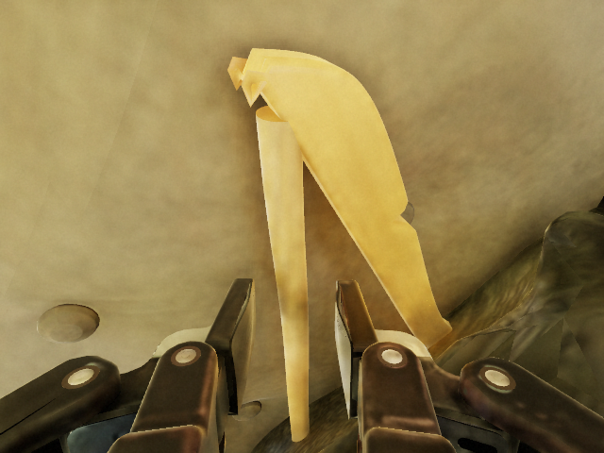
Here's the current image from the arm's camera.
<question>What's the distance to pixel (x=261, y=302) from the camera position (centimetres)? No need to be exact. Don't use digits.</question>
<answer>fourteen centimetres</answer>
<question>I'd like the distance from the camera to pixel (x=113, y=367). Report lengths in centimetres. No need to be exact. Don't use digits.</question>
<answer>seven centimetres</answer>
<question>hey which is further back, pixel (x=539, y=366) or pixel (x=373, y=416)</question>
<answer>pixel (x=539, y=366)</answer>
